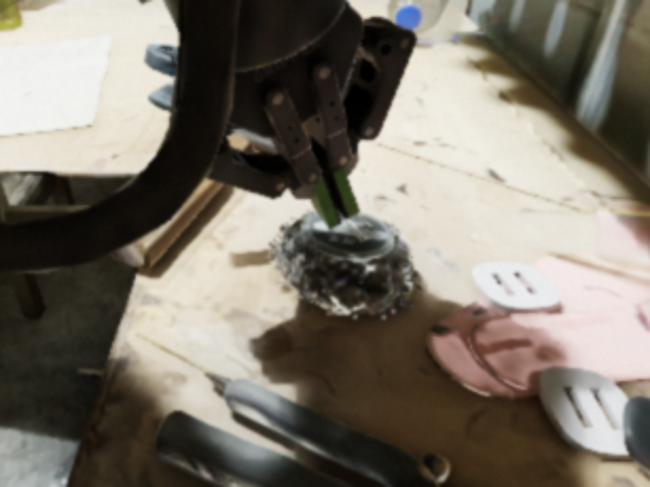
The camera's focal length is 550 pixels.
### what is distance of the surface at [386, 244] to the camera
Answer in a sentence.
The surface at [386, 244] sits 13.9 inches from the camera.

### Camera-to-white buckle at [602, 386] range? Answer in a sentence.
Seen from the camera, the white buckle at [602, 386] lies at a depth of 12.7 inches.

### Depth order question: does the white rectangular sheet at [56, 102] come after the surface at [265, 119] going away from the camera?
Yes

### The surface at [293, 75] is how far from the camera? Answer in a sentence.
Looking through the camera, the surface at [293, 75] is about 10.1 inches away.

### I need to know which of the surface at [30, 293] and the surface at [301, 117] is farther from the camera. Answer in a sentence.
Comparing the surface at [301, 117] and the surface at [30, 293], the more distant object is the surface at [30, 293].

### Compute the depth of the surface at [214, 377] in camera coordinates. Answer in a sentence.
The distance between the lens and the surface at [214, 377] is 11.2 inches.

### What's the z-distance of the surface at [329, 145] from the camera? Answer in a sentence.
The camera is separated from the surface at [329, 145] by 11.4 inches.

